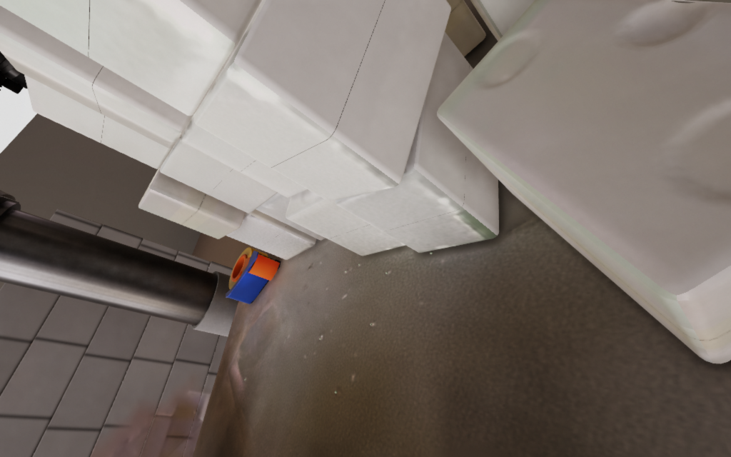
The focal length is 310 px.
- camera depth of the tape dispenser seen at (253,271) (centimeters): 72
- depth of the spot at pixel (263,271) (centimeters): 73
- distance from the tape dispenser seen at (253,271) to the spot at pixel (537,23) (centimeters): 67
